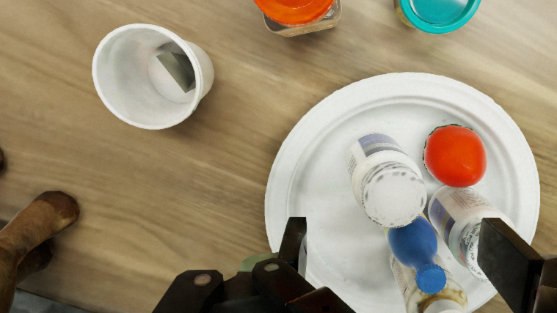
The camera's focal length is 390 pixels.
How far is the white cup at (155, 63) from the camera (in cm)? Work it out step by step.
Real size ≈ 6.2 cm
Opposite edges: (125, 121), (172, 32)
Apparent size = √((172 - 125)² + (121 - 32)²) = 101 px
Distance from the camera = focal length · real size / apparent size = 390 · 6.2 / 101 = 23.9 cm
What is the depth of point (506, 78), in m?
0.303
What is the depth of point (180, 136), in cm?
30.8
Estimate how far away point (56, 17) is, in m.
0.282
